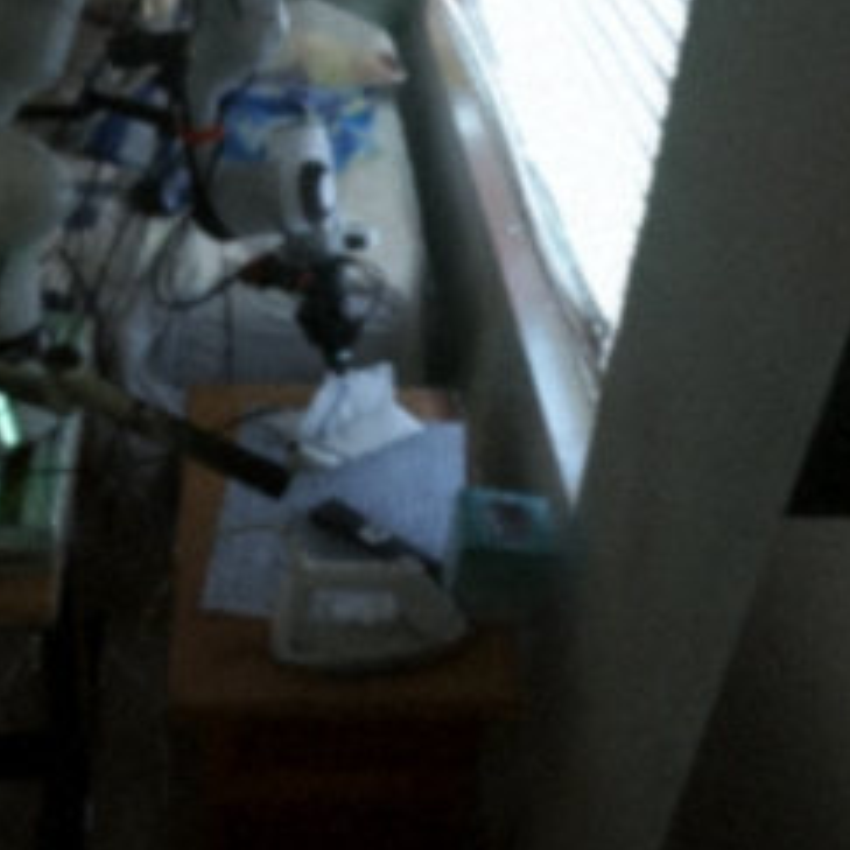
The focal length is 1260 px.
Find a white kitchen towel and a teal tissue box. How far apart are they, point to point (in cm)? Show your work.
White kitchen towel: pixel (337, 421), depth ≈ 186.2 cm
Teal tissue box: pixel (498, 592), depth ≈ 155.2 cm
Gap in the image plane ≈ 32.2 cm
Depth gap = 186.2 - 155.2 = 31.0 cm
Straight-line distance = √(gap in the image plane² + depth gap²) = √(32.2² + 31.0²) = 44.7 cm
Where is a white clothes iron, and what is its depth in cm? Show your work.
Position in the image: (383, 638)
Edge pixels: (271, 598), (475, 641)
Size in the image = √((475 - 271)² + (641 - 598)²) = 208 px
Actual size ≈ 25.4 cm
Depth = focal length · actual size / size in the image = 1260 · 25.4 / 208 = 153.9 cm
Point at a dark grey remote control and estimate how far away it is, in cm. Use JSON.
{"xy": [327, 515], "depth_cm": 168.0}
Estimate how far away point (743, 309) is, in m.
1.065
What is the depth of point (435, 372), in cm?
278.3
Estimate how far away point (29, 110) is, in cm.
166.7
